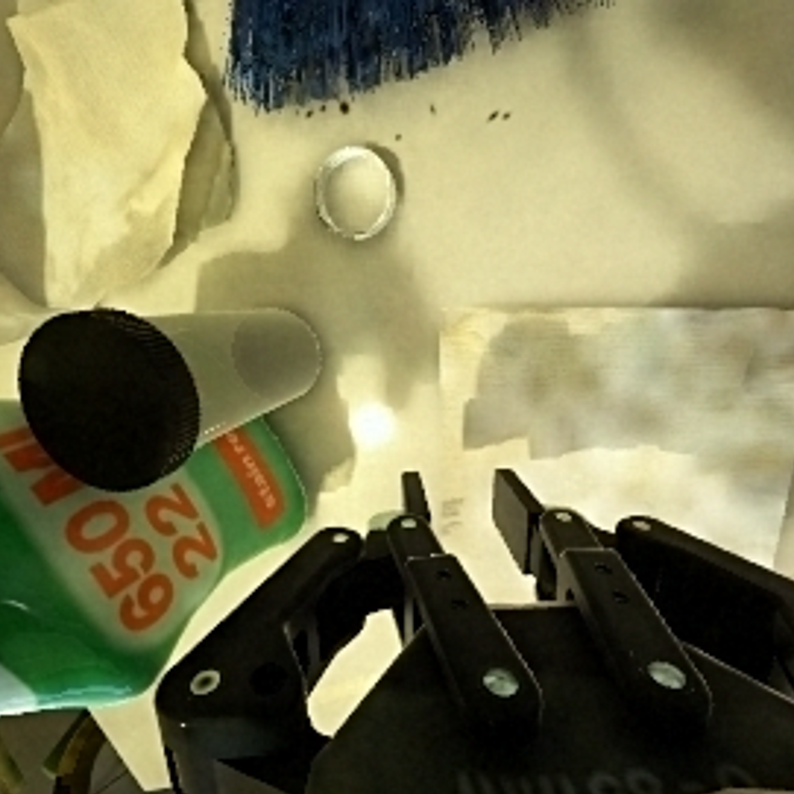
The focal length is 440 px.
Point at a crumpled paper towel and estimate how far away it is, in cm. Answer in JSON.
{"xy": [101, 171], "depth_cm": 21.5}
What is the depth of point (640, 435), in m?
0.187
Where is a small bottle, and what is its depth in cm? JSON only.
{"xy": [282, 367], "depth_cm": 17.4}
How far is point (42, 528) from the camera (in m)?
0.124
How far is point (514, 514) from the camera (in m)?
0.144
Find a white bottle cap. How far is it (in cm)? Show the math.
Pixel: (353, 203)
Edge pixels: (314, 191), (395, 191)
Size in pixels = 395 - 314 = 81 px
Physical size ≈ 3.5 cm
Depth = focal length · physical size / size in pixels = 440 · 3.5 / 81 = 19.0 cm
